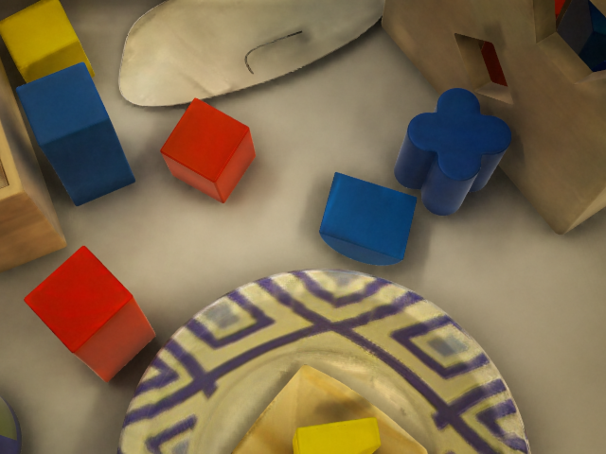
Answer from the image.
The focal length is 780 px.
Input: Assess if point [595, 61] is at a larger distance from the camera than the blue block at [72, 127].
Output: yep
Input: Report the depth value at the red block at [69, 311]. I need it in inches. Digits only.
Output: 10.9
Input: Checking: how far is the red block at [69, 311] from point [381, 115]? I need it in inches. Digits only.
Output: 7.0
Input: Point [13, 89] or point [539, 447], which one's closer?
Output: point [539, 447]
